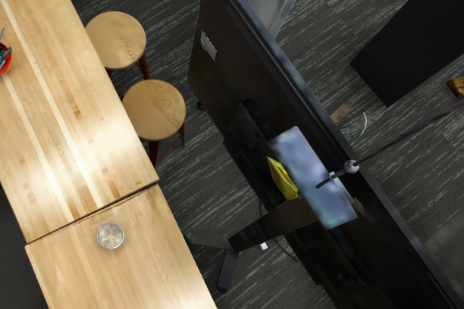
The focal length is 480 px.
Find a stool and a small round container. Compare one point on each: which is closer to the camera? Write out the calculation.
Stool: at (152, 101), depth ≈ 244.1 cm
Small round container: at (110, 228), depth ≈ 191.5 cm
Compare the depths: 191.5 < 244.1
Closer to the camera: small round container
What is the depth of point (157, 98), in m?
2.447
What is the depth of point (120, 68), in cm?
246.8
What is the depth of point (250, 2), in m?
3.039
